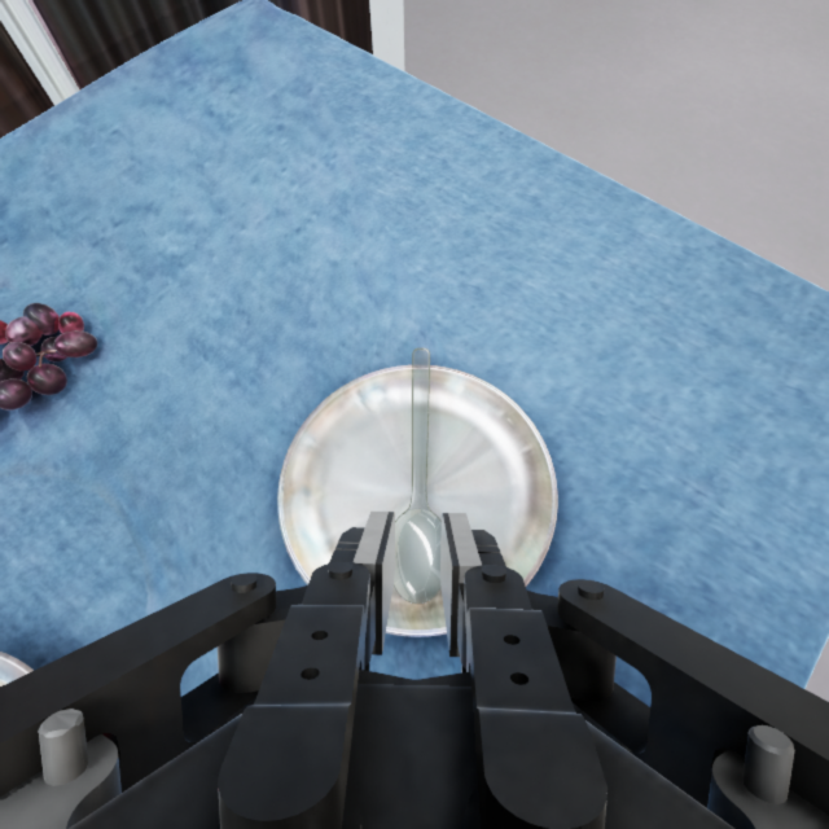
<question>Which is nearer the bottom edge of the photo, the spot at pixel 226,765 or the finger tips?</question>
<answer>the spot at pixel 226,765</answer>
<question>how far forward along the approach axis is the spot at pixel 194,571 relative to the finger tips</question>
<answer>0.107 meters</answer>
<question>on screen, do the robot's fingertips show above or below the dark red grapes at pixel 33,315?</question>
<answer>below</answer>
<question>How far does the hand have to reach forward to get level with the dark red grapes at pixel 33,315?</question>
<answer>0.167 meters</answer>
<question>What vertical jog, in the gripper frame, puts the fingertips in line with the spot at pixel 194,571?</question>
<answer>down: 0.058 meters</answer>
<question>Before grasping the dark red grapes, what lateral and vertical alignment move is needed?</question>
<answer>left: 0.219 meters; up: 0.067 meters</answer>
